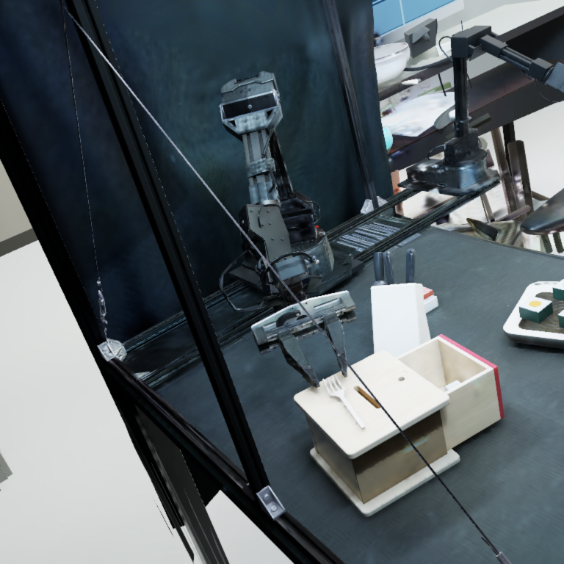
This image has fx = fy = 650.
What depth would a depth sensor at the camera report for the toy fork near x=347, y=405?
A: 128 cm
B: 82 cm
B
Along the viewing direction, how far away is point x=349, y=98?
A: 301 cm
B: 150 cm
B
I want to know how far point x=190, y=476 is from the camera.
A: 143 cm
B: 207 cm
A
